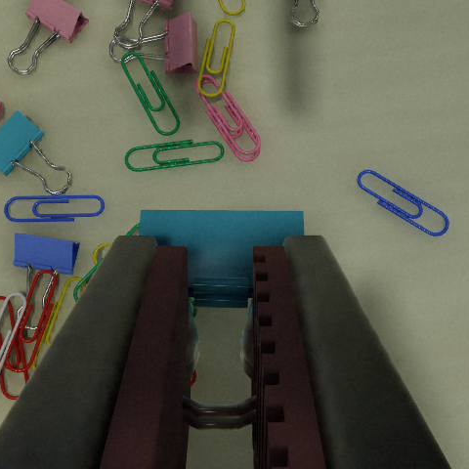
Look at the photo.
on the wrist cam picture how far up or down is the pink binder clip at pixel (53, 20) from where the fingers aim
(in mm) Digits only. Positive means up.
15
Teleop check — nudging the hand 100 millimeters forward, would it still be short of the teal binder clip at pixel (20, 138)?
Yes
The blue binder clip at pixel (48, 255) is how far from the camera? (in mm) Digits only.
230
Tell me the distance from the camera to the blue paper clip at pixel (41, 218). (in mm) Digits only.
237
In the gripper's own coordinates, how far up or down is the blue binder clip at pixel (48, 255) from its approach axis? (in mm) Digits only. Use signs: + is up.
-54
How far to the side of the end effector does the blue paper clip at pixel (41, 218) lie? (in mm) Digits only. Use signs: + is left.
61
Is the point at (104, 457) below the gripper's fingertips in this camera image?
Yes
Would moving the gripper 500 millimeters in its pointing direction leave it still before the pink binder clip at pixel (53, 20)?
No
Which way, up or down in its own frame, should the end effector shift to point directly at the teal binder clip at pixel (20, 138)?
down
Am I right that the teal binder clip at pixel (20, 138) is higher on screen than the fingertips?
Yes
